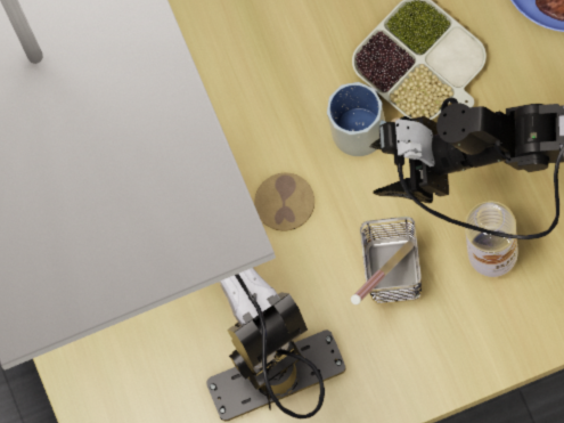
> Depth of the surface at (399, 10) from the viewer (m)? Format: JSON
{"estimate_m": 4.85}
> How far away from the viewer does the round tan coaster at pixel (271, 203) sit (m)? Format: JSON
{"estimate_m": 4.79}
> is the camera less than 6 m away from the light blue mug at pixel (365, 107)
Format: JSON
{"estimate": true}
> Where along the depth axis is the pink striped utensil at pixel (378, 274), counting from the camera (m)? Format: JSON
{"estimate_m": 4.64}
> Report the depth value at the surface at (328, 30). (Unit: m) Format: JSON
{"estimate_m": 4.87}
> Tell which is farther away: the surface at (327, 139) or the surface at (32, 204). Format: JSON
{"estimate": "surface at (327, 139)"}
